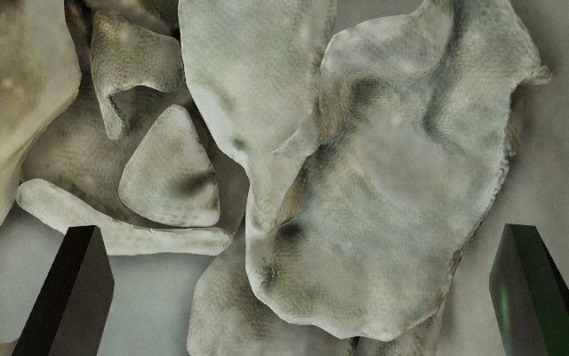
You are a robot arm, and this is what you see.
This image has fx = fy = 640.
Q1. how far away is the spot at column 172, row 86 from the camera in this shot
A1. It's roughly 8.3 inches from the lens.

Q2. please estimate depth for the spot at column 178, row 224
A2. Looks like 8.2 inches.

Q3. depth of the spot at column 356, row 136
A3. Depth: 8.4 inches.

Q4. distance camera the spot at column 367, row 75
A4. The camera is 8.4 inches from the spot at column 367, row 75.

